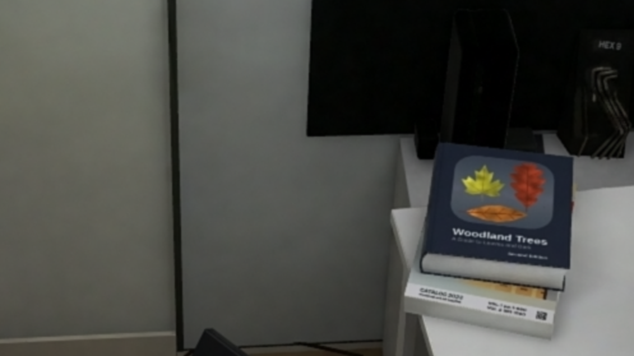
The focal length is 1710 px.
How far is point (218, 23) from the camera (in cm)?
278.6
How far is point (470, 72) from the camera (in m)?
2.728
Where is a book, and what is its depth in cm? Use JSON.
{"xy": [476, 208], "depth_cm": 247.6}
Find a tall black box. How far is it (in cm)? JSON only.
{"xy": [471, 102], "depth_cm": 277.2}
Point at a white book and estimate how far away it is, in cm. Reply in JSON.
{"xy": [427, 300], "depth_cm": 238.9}
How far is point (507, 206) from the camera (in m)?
2.483
